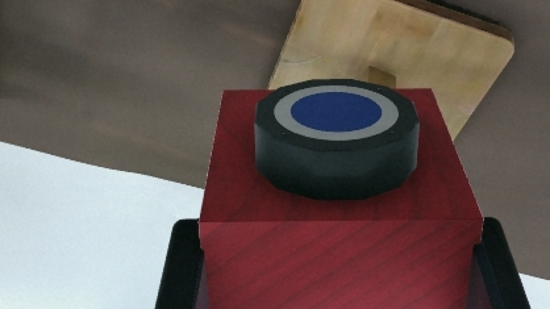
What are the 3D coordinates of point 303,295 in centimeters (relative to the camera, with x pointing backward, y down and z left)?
(-13.5, 2.5, -0.5)

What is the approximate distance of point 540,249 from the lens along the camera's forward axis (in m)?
0.736

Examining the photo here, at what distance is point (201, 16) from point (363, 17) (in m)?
0.128

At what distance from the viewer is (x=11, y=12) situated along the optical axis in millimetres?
613

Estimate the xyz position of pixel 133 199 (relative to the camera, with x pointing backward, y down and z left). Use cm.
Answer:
(-77.4, 4.5, 14.2)

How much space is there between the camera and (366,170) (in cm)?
12.9

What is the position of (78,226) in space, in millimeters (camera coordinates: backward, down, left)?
(-824, 77, 210)

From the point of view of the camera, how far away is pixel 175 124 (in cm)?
68.2

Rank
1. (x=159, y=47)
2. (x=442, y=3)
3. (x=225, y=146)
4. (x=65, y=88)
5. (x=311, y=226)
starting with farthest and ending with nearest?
(x=65, y=88)
(x=159, y=47)
(x=442, y=3)
(x=225, y=146)
(x=311, y=226)

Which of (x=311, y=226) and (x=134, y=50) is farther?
(x=134, y=50)

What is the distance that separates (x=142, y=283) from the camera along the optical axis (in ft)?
2.924

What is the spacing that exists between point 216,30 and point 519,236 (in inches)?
14.01

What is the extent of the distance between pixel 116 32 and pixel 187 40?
2.27 inches

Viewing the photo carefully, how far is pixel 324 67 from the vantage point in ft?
1.929

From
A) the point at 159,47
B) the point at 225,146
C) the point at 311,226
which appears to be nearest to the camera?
the point at 311,226

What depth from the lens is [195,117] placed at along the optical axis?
2.207ft

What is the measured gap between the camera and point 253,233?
12.9 centimetres

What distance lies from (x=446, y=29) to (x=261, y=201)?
0.442m

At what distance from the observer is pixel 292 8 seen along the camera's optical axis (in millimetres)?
570

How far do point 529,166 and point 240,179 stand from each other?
0.561 metres

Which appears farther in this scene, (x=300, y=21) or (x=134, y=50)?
(x=134, y=50)

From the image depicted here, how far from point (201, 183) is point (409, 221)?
61.7 centimetres
